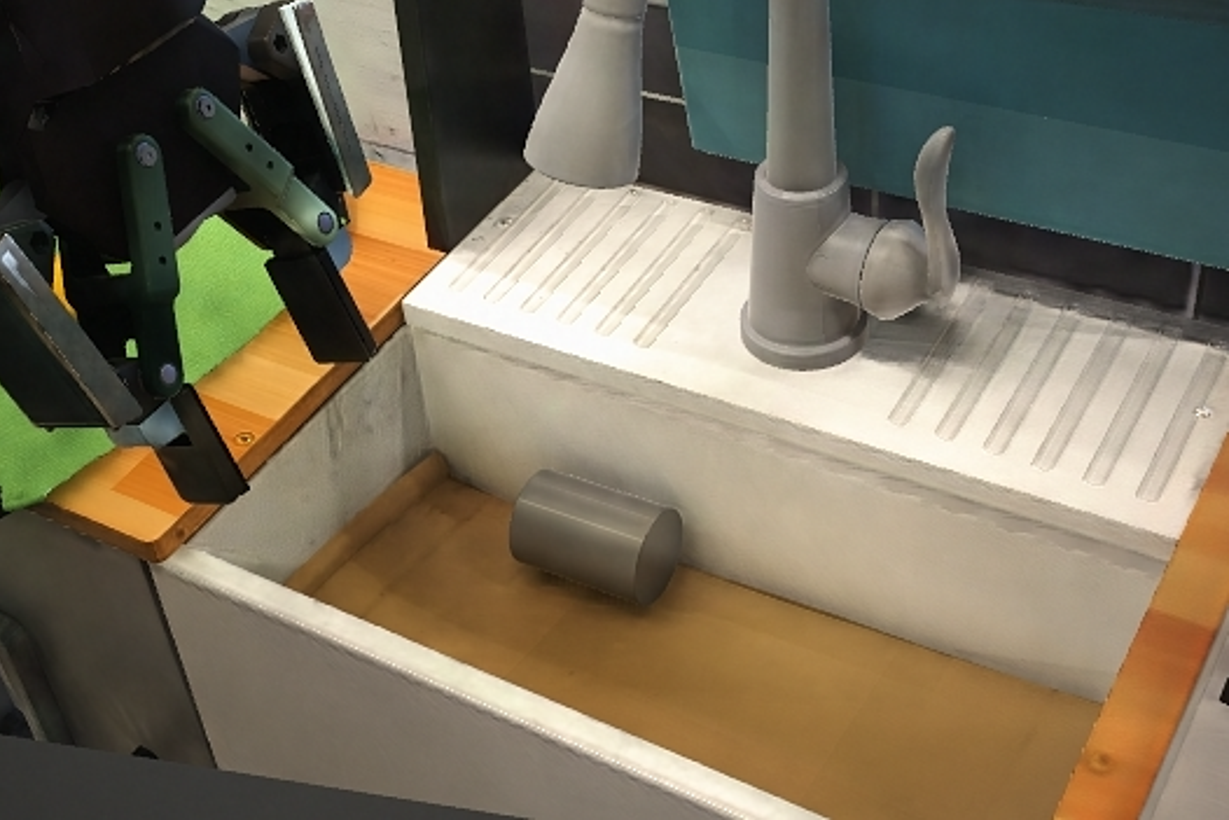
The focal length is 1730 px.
Q1. The grey cylinder at pixel (615,526), length end to end, in cm?
A1. 7.2 cm

Q2. Estimate the camera's range to the faucet handle at pixel (893,269). In cm, please.
A2. 62.5 cm

Q3. Judging by the image, how wide do you think the grey cylinder at pixel (615,526) is, in cm?
A3. 4.2 cm

Q4. Which one is farther, camera-wise: the grey faucet at pixel (599,120) or the grey cylinder at pixel (615,526)?
A4. The grey cylinder

Q5. Can you estimate how far the grey faucet at pixel (599,120) is from the faucet handle at pixel (893,269), in cm?
A5. 14.3 cm

